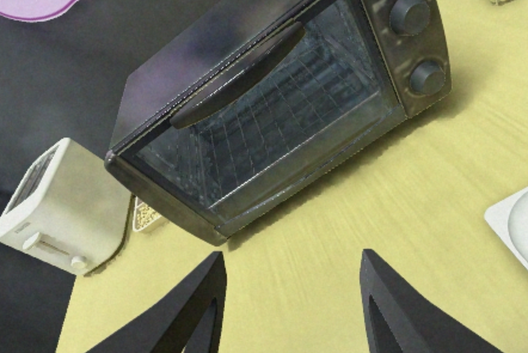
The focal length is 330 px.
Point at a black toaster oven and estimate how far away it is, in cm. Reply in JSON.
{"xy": [348, 74], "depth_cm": 34.4}
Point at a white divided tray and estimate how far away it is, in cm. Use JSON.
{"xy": [152, 225], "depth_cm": 59.5}
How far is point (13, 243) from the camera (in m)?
0.542
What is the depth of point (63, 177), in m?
0.586
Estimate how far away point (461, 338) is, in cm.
6.1
